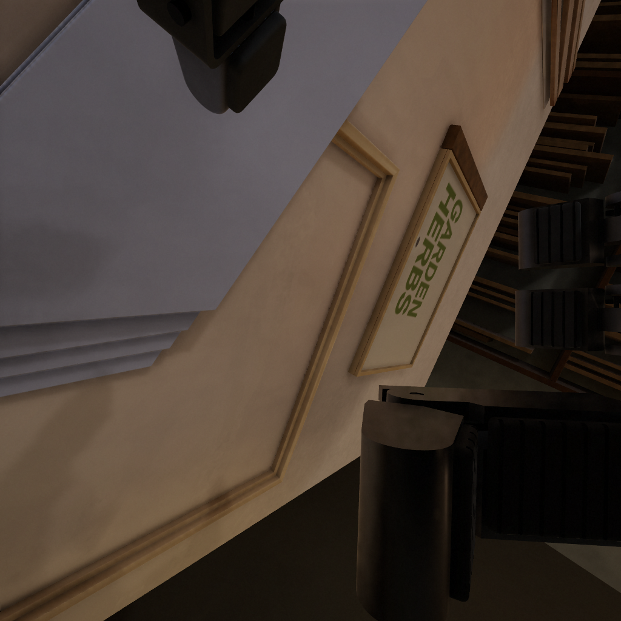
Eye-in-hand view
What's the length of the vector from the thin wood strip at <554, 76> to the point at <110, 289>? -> About 89.3cm
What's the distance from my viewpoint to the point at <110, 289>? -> About 18.1cm
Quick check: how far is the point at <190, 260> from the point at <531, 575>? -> About 193.7cm
